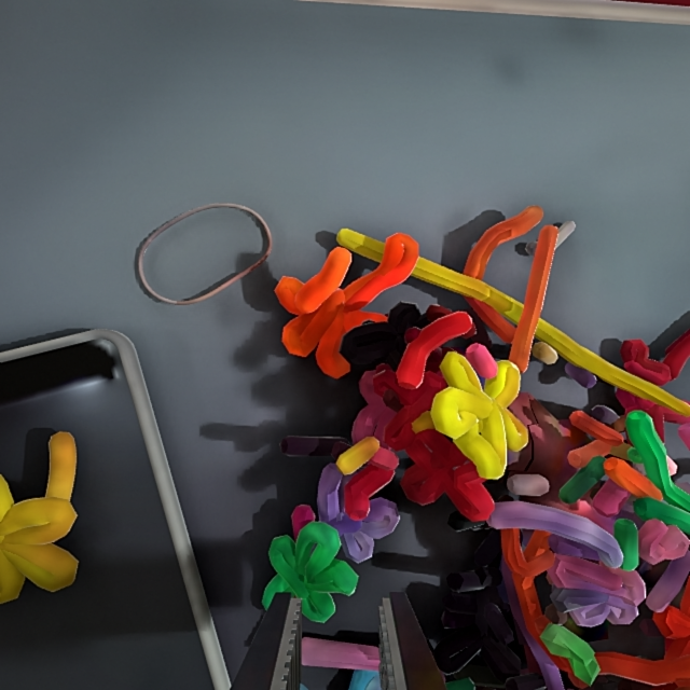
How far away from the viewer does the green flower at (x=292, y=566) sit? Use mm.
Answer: ~154 mm
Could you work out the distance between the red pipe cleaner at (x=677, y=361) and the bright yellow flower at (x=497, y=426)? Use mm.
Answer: ~106 mm
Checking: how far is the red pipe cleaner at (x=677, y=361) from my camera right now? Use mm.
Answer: ~184 mm
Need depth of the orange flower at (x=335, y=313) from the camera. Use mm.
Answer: ~158 mm
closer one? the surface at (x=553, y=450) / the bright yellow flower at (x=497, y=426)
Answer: the bright yellow flower at (x=497, y=426)
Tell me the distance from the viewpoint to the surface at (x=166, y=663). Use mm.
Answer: ~147 mm
